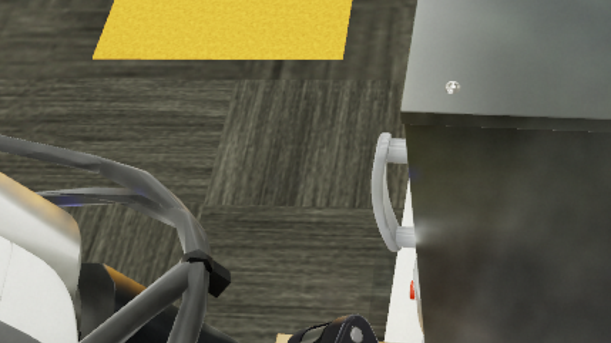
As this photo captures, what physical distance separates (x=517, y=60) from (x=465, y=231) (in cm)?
9.8

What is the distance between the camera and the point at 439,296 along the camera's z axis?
1.631 ft

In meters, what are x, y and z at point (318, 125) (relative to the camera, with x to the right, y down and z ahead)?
(0.031, -0.098, 1.968)

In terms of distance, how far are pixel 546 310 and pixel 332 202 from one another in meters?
1.339

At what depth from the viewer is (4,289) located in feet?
0.524

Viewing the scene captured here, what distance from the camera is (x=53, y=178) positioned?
1.983m

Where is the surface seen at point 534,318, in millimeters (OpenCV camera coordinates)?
(133, 85, 497)

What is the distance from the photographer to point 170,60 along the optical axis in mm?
2173

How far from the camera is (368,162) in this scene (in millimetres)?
1880

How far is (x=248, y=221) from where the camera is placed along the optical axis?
1828mm

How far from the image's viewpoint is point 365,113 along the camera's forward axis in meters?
1.972

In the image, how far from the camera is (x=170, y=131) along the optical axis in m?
2.023

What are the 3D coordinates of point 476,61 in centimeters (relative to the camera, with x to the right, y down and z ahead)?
(7.6, -4.8, 38.9)

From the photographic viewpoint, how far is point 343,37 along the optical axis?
213.7 centimetres

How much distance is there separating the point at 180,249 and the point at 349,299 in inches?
14.62
